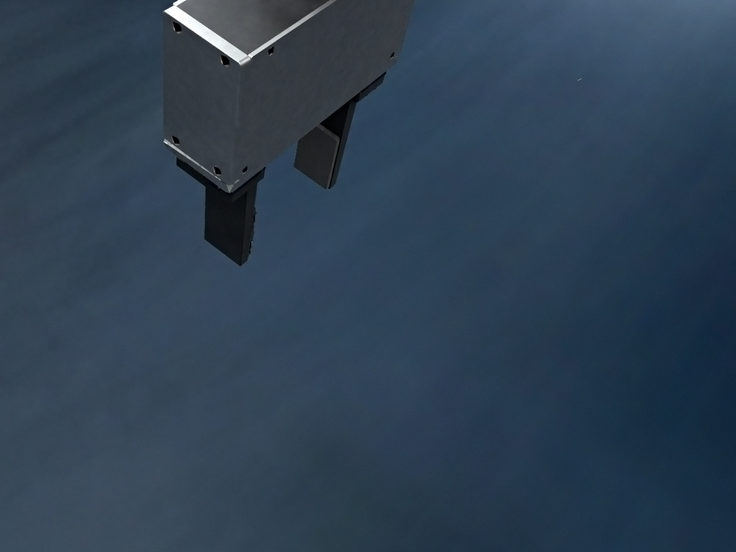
(1) Find the distance between the point at (235,315) and the camera. Round it.
Solution: approx. 0.92 metres
(2) distance the point at (611,170) and the point at (211,75)
Round it.
Solution: approx. 0.84 metres
(3) Along the optical axis, what's the offset from the point at (211,75) to the point at (13,156)? Round it.
Solution: approx. 0.67 metres
(4) The point at (359,508) or the point at (402,320), which one's closer?
Solution: the point at (359,508)
(5) Find the distance between the point at (284,520) and the camera. Round it.
Solution: approx. 0.77 metres
(6) Give an estimate of the distance between the point at (359,508) and the point at (402,320). Round it.
Solution: approx. 0.22 metres
